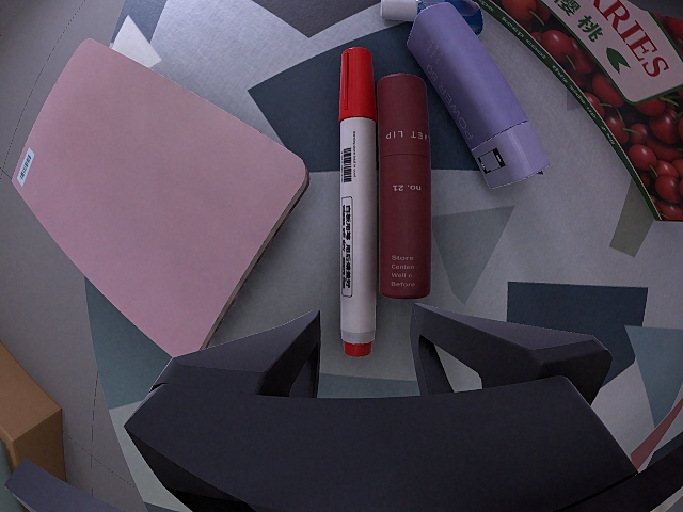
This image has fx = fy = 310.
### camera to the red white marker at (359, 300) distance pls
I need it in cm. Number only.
12.8

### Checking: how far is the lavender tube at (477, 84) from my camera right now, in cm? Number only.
10.2

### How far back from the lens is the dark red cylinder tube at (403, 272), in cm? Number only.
12.1

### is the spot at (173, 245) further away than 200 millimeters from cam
no

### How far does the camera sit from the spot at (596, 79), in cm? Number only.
10.9

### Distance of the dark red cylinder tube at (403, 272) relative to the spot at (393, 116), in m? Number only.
0.063

